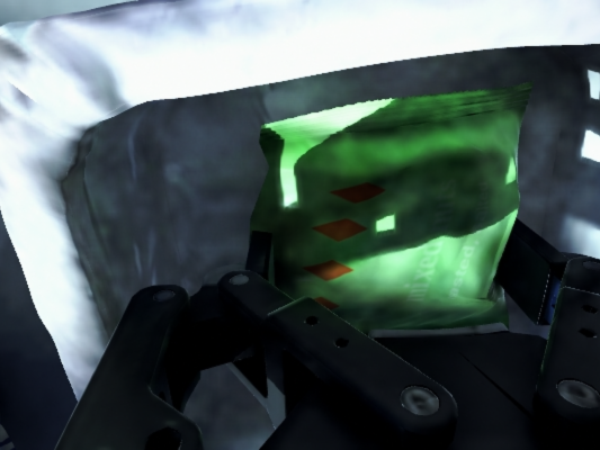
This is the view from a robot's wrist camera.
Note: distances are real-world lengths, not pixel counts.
[request] So how far is the point at <221, 56> from the point at <169, 326>? Roughly is fine.
[reply] approximately 0.06 m
[request] From this vantage point, how far off is the point at <169, 326>? Roughly is fine.
[reply] approximately 0.10 m
[request] Can you tell how far the point at <329, 53> is from the camera? Roughly is fine.
[reply] approximately 0.08 m
[request] From where the camera sits, does the point at <53, 221> lie nearer than the point at <221, 127>? True or false?
[reply] true
[request] Depth estimate for the point at <256, 125>, please. Roughly is fine.
[reply] approximately 0.16 m
[request] What is the direct line distance between the point at <256, 125> and the point at <329, 53>? Roughly is fine.
[reply] approximately 0.08 m
[request] Could you tell me how far apart the point at <521, 89> and the point at <221, 127> really are? Roughly is fine.
[reply] approximately 0.10 m
